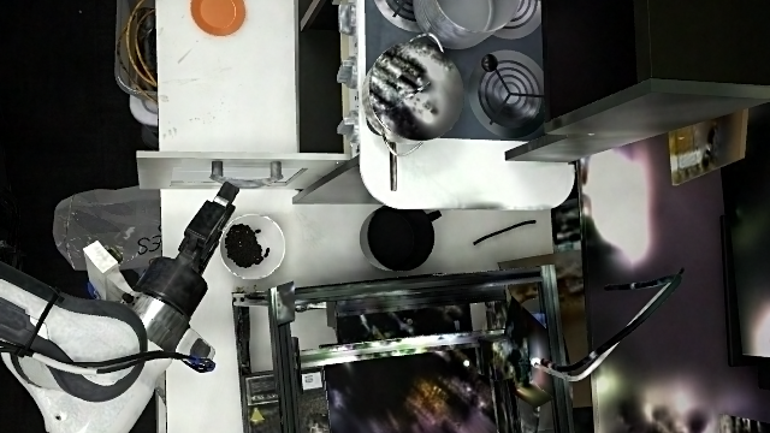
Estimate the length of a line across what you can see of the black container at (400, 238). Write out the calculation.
Real span ≈ 13.6 cm
Edges: (359, 234), (434, 243)
Apparent span = √((434 - 359)² + (243 - 234)²) = 76 px
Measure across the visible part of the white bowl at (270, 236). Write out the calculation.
Real span ≈ 11.6 cm
Edges: (252, 214), (252, 280)
Apparent span = 280 - 214 = 66 px
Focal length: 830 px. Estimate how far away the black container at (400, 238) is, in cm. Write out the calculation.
Depth = focal length × real span / apparent span = 830 × 13.6 / 76 = 148.5 cm
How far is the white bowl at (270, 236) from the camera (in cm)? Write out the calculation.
Depth = focal length × real span / apparent span = 830 × 11.6 / 66 = 145.9 cm
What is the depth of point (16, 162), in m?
2.211
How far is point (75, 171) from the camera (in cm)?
225.1
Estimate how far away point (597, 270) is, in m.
1.152
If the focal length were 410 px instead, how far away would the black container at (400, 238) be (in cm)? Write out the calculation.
Depth = focal length × real span / apparent span = 410 × 13.6 / 76 = 73.4 cm
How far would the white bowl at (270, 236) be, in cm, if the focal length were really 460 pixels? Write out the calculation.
Depth = focal length × real span / apparent span = 460 × 11.6 / 66 = 80.8 cm
